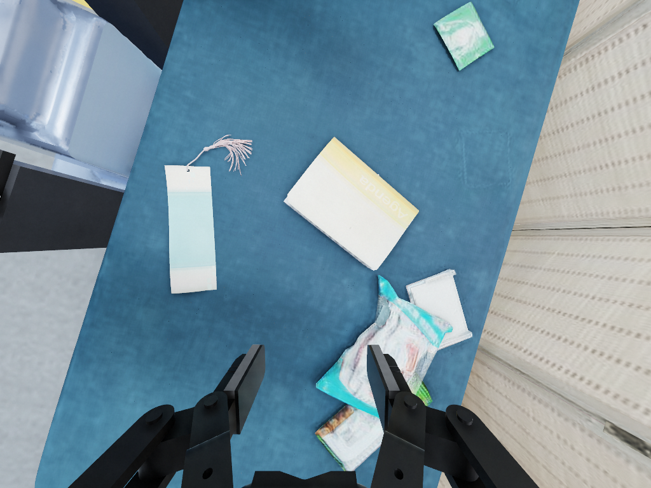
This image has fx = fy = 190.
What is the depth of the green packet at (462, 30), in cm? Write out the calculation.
Actual size: about 9.7 cm
Endpoints: (452, 12), (477, 58)
Size in pixels = sqrt((477 - 452)^2 + (58 - 12)^2) = 52 px
Distance from the camera = focal length * actual size / size in pixels = 190 * 9.7 / 52 = 35.4 cm
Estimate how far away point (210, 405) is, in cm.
7.8
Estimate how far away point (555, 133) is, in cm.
55.8
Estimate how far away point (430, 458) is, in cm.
7.4
